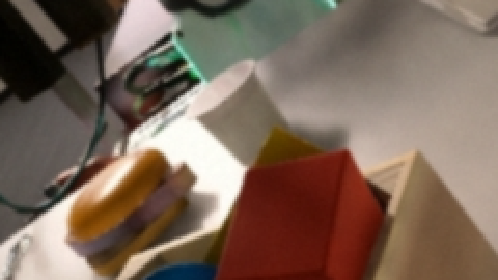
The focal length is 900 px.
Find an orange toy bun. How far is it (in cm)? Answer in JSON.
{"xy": [117, 183], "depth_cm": 51.3}
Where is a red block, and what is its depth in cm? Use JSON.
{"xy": [293, 243], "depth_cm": 22.5}
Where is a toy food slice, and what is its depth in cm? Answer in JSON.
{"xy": [113, 262], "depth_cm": 50.7}
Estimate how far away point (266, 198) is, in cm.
24.2
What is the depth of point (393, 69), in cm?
49.4
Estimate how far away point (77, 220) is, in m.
0.513
